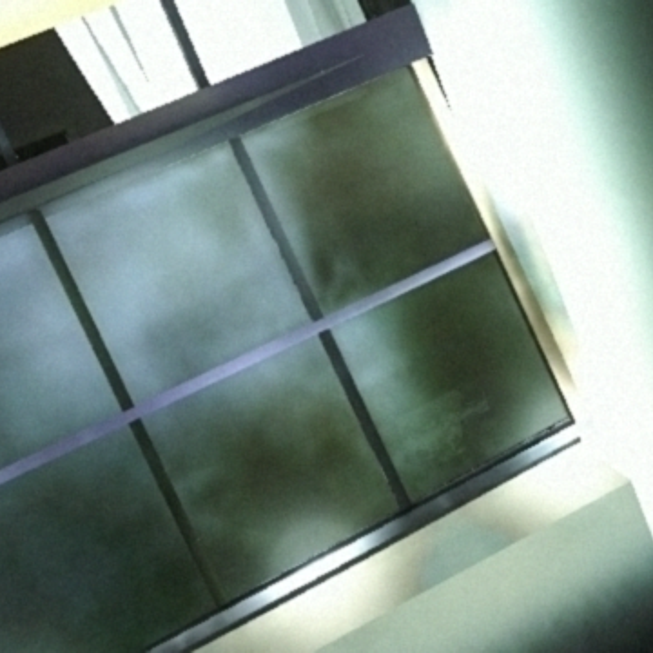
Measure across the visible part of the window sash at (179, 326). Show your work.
Actual size ≈ 84.7 cm
Edge pixels: (103, 161), (300, 587)
Apparent size = sqrt((300 - 103)^2 + (587 - 161)^2) = 469 px
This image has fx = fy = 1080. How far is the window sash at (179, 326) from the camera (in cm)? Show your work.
Depth = focal length * actual size / apparent size = 1080 * 84.7 / 469 = 195.0 cm
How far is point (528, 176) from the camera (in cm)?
210.7
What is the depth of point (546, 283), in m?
2.159
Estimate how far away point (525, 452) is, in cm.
209.0
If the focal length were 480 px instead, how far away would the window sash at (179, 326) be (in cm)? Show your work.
Depth = focal length * actual size / apparent size = 480 * 84.7 / 469 = 86.7 cm
